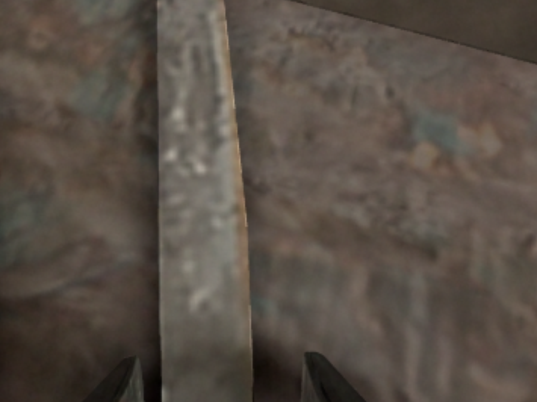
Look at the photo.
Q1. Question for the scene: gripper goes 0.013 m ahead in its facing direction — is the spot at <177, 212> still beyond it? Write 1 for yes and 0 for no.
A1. 1

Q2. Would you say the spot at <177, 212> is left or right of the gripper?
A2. left

